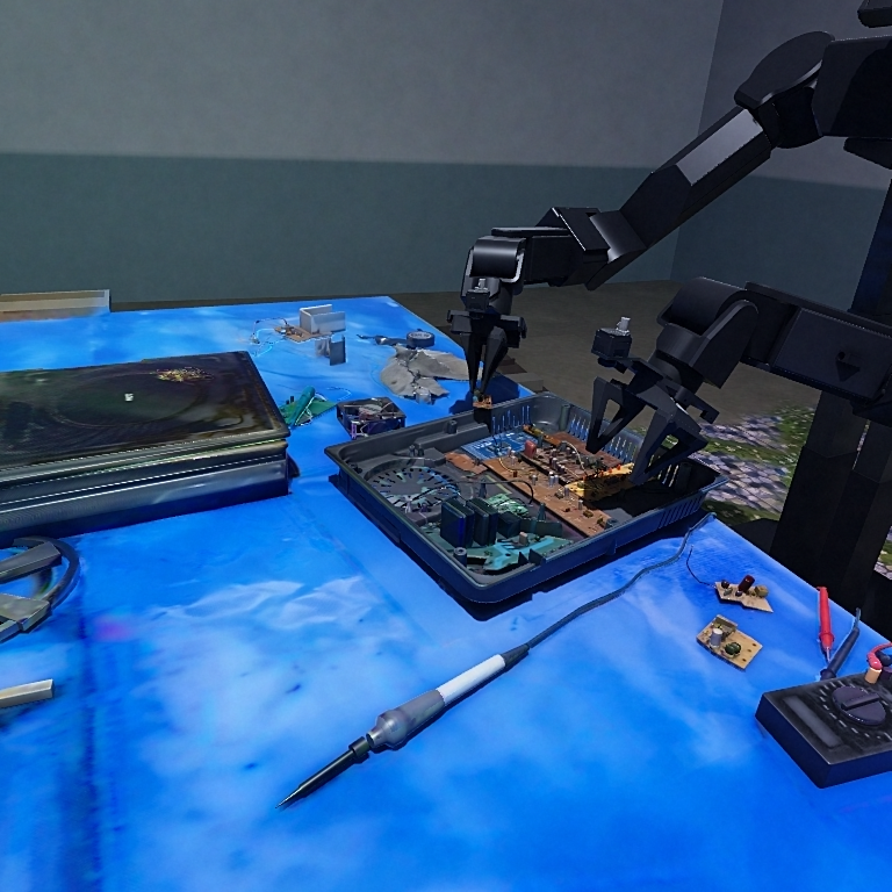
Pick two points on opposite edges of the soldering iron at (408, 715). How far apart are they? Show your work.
Real size ≈ 20.0 cm
Edges: (281, 801), (507, 650)
Size in the image = √((507 - 281)² + (801 - 650)²) = 272 px
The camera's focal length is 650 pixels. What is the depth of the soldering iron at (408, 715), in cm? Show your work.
Depth = focal length × real size / size in the image = 650 × 20.0 / 272 = 47.8 cm
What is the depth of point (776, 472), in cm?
246.7
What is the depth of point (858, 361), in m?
0.629
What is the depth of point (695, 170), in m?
1.011
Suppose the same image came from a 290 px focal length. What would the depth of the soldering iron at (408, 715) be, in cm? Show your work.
Depth = focal length × real size / size in the image = 290 × 20.0 / 272 = 21.3 cm
